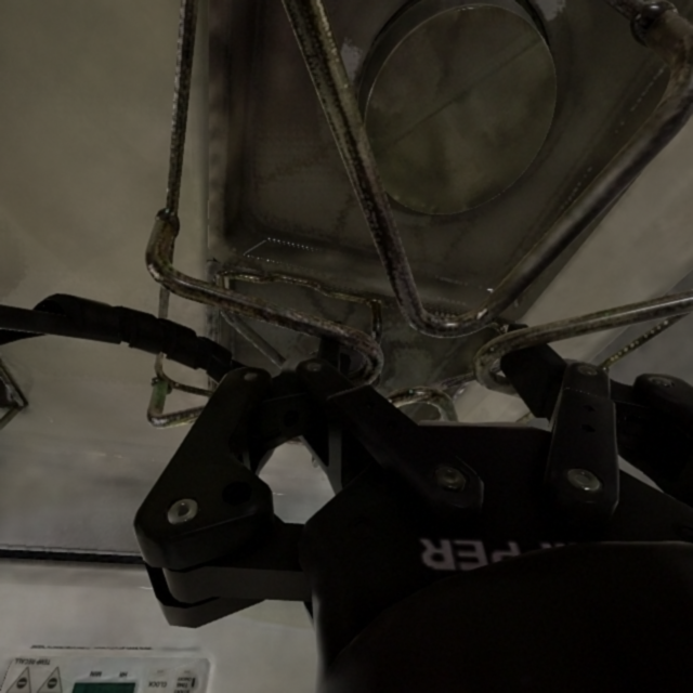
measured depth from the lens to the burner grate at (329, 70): 7.6 cm
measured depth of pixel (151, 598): 32.3 cm
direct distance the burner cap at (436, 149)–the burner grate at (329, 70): 12.4 cm
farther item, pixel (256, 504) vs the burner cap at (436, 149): the burner cap at (436, 149)
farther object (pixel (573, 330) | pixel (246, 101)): pixel (246, 101)
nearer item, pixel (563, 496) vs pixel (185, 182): pixel (563, 496)
